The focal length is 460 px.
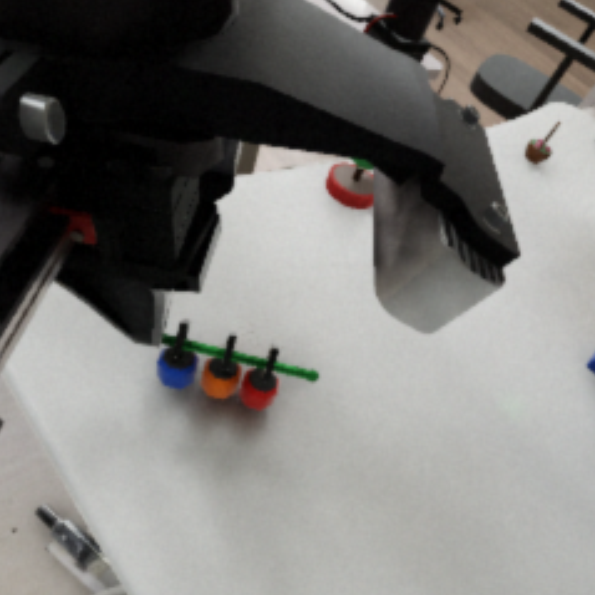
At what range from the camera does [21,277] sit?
81 mm

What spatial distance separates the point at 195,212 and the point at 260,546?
0.12 meters

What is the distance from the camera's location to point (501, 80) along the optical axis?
67.13 inches

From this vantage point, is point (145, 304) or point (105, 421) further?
point (105, 421)

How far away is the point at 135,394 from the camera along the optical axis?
0.624 ft

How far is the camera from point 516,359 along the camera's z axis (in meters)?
0.27

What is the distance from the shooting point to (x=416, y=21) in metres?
0.63

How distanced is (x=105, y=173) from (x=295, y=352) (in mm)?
149

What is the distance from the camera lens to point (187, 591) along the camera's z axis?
146 millimetres

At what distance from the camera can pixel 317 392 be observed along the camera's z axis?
0.22m

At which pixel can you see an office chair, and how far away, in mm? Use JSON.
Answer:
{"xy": [496, 83], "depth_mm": 1671}

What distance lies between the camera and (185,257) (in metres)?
0.11

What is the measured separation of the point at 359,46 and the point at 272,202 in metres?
0.19

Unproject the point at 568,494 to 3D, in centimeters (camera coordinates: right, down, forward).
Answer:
(13.9, 10.3, 21.7)

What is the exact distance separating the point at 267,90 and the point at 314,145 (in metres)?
0.01

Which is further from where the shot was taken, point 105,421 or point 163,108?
point 105,421

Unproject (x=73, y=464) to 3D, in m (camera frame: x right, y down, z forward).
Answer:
(-0.082, 0.064, 0.165)

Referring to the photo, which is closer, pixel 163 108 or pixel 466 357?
pixel 163 108
